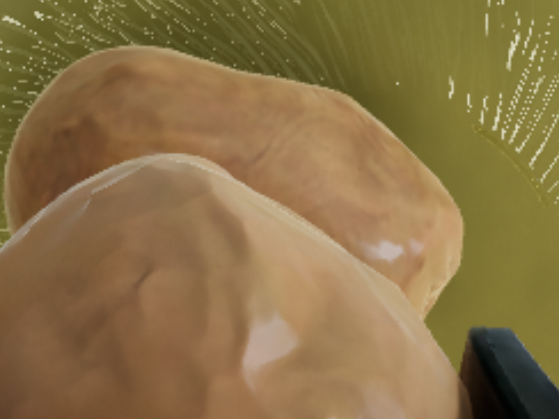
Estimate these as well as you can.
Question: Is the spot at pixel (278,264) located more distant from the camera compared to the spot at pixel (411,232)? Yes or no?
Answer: No

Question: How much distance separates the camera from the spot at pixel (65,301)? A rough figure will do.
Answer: Roughly 4 inches.

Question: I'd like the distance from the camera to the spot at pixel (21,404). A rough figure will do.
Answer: Estimated at 4 inches.

